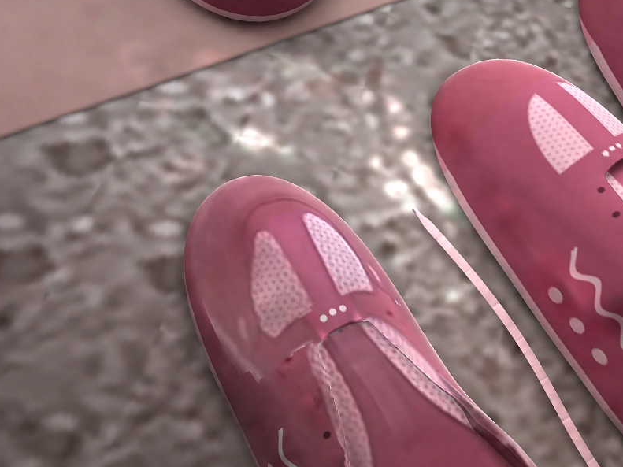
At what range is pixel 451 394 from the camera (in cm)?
30.2

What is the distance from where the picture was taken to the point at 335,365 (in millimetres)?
311

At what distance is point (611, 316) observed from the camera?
36.3 cm

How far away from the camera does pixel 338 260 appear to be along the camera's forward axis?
336mm

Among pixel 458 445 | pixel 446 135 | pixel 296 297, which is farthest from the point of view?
pixel 446 135

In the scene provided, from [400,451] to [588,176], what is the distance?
0.180m

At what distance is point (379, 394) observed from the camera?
302mm

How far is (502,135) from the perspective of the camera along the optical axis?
1.292 feet

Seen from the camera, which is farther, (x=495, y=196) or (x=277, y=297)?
(x=495, y=196)

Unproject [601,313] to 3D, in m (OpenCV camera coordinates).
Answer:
(0.154, 0.042, 0.368)

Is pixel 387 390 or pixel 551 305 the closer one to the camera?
pixel 387 390

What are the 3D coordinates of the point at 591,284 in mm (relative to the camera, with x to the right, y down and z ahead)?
(149, 27, 367)

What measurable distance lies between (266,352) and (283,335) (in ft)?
0.040

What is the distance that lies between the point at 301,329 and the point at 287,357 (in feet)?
0.045

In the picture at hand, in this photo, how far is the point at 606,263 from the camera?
1.170ft

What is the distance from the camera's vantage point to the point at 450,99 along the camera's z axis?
1.414 feet

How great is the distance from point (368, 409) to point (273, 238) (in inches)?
3.62
